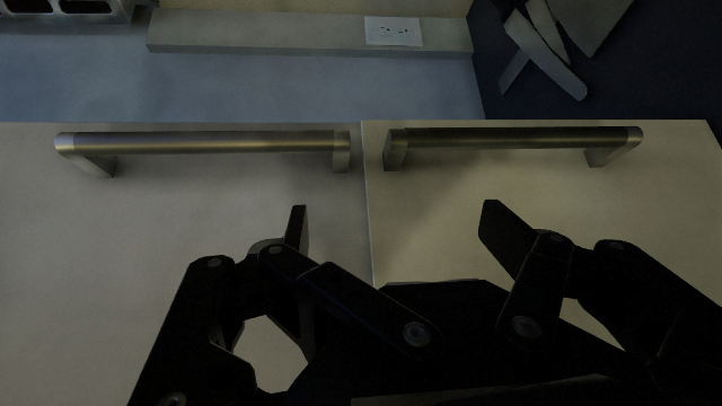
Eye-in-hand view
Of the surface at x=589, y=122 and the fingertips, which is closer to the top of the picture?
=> the surface at x=589, y=122
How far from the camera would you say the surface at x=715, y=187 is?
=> 0.25 m
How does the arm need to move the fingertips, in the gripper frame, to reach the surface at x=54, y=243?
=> left by 0.20 m, down by 0.03 m and forward by 0.04 m
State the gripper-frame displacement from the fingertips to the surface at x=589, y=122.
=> right by 0.18 m, up by 0.03 m and forward by 0.10 m
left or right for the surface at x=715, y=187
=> right
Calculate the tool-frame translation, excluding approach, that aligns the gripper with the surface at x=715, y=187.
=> right by 0.26 m and down by 0.02 m
